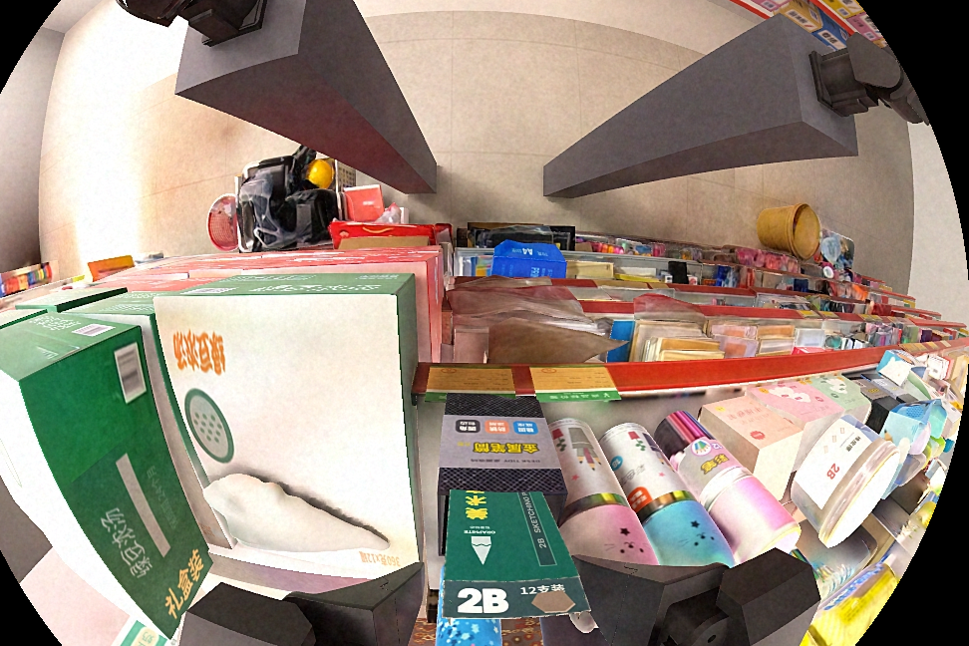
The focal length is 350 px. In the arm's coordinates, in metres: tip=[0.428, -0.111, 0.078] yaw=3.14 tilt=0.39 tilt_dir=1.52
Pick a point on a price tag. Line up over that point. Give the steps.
Price tag: at (587, 386)
Where the gripper would land: (494, 515)
Gap right in the image ≈ 0.086 m
Gap up in the image ≈ 0.021 m
Image right, in the arm's axes = (cos(yaw), sin(yaw)) = (cos(3.14), sin(3.14)) = (-1.000, 0.002)
Image up, in the arm's axes = (-sin(yaw), cos(yaw)) = (-0.002, -1.000)
Move = gap right × image right + gap up × image up = 0.086 × (-1.000, 0.002) + 0.021 × (-0.002, -1.000) = (-0.086, -0.021) m
New position = tip + move = (0.428, -0.111) + (-0.086, -0.021) = (0.342, -0.132) m
Distance to move = √((-0.086)² + (-0.021)²) = 0.089 m
Already lined up (within 0.02 m)? 0.089 ≥ 0.02, so no
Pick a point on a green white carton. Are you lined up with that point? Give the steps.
Green white carton: at (113, 469)
Where the gripper would land: (494, 515)
Gap right in the image ≈ -0.286 m
Gap up in the image ≈ -0.006 m (measured parallel to the ground, though from here the point appears above the landing spot)
Image right, in the arm's axes = (cos(yaw), sin(yaw)) = (cos(3.14), sin(3.14)) = (-1.000, 0.002)
Image up, in the arm's axes = (-sin(yaw), cos(yaw)) = (-0.002, -1.000)
Move = gap right × image right + gap up × image up = -0.286 × (-1.000, 0.002) + (-0.006) × (-0.002, -1.000) = (0.286, 0.005) m
New position = tip + move = (0.428, -0.111) + (0.286, 0.005) = (0.714, -0.106) m
Distance to move = √(0.286² + 0.005²) = 0.286 m
Lined up (within 0.02 m)? 0.286 ≥ 0.02, so no
